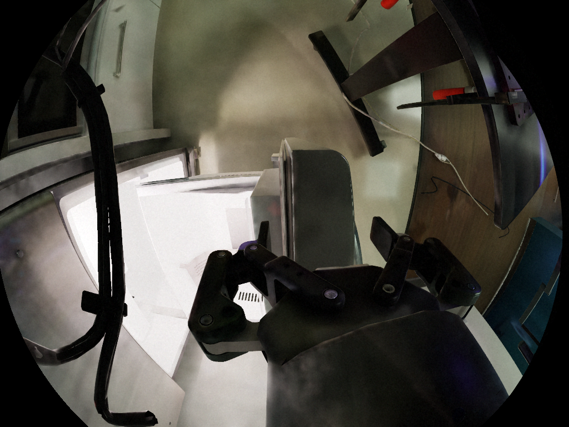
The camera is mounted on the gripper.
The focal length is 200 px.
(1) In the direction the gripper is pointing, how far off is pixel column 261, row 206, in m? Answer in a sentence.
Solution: The along-axis distance from the fingertips to pixel column 261, row 206 works out to 0.067 m.
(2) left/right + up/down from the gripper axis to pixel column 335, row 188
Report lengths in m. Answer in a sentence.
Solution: Aiming the tool tip at pixel column 335, row 188 without moving forward requires 0.017 m right and 0.026 m up.
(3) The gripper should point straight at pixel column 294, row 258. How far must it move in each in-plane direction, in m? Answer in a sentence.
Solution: The alignment correction needed for pixel column 294, row 258 in the end effector's frame is 0.020 m left and 0.056 m down.
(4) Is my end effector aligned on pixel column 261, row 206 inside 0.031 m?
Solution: no
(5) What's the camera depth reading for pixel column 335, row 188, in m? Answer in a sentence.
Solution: The picture puts pixel column 335, row 188 at a depth of 0.183 m.
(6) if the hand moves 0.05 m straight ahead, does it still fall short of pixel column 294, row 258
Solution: no
